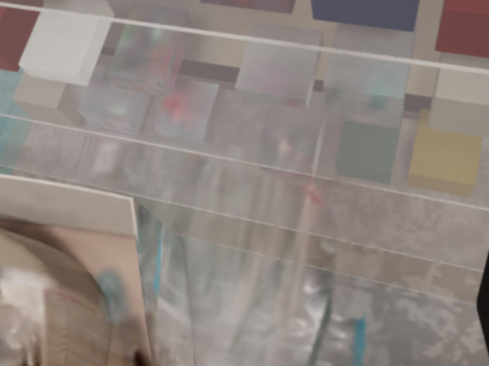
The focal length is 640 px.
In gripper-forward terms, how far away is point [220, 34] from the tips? Around 29.9 centimetres
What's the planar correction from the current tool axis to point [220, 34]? Left: 0.5 centimetres, down: 7.3 centimetres
